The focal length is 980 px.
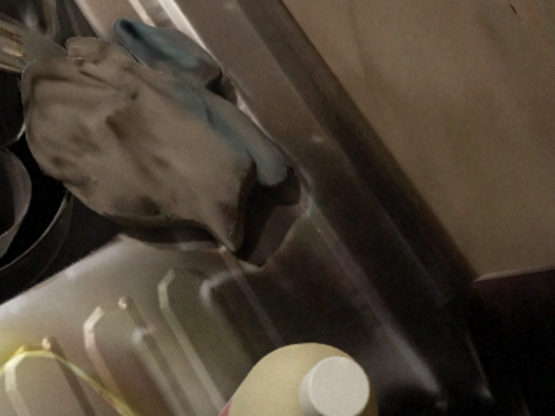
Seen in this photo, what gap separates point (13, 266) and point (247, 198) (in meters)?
0.184

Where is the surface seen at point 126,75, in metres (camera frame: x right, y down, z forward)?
(-0.117, -0.103, 0.755)

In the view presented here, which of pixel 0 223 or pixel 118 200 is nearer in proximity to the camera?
pixel 118 200

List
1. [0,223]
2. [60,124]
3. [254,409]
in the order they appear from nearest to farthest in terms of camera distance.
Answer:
1. [254,409]
2. [60,124]
3. [0,223]

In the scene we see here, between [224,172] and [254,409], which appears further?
[224,172]

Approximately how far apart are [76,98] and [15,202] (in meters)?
0.116

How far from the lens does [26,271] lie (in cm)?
77.6

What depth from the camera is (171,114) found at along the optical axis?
0.747 metres

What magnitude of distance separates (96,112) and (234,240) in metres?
0.143

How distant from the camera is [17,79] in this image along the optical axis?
0.797m

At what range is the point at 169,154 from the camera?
742mm

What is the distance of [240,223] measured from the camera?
2.488 ft

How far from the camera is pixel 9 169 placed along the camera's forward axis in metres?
0.764

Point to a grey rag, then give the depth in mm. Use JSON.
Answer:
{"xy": [126, 139], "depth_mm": 734}

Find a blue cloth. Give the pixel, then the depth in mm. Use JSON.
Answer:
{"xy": [271, 164], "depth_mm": 773}

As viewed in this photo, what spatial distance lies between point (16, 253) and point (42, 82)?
0.176 m

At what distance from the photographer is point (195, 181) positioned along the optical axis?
74.3cm

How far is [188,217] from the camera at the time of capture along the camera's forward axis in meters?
0.750

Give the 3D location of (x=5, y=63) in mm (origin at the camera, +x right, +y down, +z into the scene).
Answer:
(-208, -110, 741)
